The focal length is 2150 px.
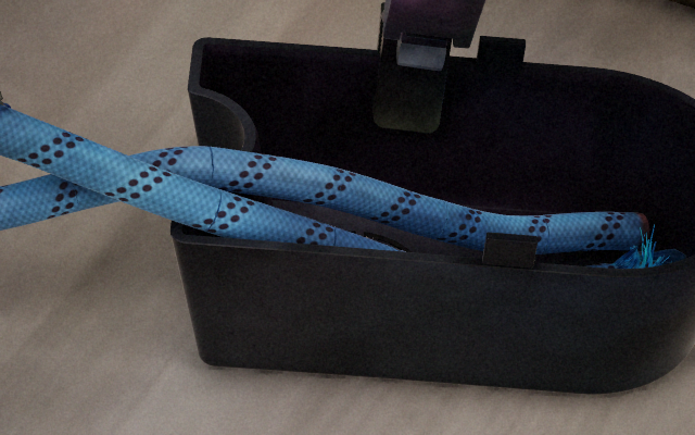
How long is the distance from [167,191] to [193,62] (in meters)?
0.079

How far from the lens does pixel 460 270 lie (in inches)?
24.26

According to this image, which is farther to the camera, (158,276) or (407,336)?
(158,276)

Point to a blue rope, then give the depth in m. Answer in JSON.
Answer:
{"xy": [46, 154], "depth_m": 0.595}

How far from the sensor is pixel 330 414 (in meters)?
0.647

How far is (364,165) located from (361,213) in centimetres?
6.2

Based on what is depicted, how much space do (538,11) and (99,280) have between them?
218 mm

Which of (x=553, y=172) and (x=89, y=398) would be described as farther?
(x=553, y=172)

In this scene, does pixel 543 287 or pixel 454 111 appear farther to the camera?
pixel 454 111

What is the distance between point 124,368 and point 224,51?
10.6 cm

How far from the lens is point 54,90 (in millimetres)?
750

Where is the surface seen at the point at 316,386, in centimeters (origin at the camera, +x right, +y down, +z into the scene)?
(-0.9, 5.1, 65.5)

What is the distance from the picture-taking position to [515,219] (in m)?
0.675

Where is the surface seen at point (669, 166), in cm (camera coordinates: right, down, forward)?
(10.3, -1.6, 69.1)

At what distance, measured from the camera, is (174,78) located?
0.760 meters

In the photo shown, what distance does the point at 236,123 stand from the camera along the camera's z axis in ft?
2.162

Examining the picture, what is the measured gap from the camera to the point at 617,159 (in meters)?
0.700

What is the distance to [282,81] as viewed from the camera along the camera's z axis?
27.07 inches
